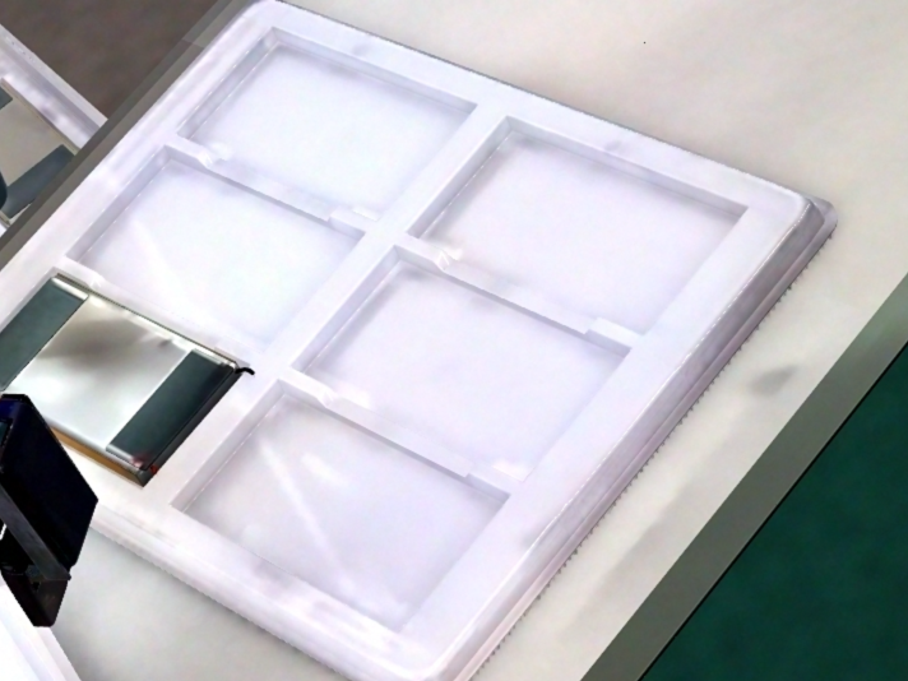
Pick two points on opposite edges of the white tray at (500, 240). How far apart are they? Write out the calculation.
Real span ≈ 25.8 cm
Edge pixels: (156, 566), (539, 94)
Apparent span = √((539 - 156)² + (566 - 94)²) = 608 px
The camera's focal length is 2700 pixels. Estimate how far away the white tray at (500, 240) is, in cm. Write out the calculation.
Depth = focal length · real span / apparent span = 2700 · 25.8 / 608 = 114.6 cm
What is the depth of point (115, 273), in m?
1.181
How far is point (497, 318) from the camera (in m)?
1.080
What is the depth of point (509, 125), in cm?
113.7
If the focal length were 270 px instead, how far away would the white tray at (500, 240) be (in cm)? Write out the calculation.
Depth = focal length · real span / apparent span = 270 · 25.8 / 608 = 11.5 cm
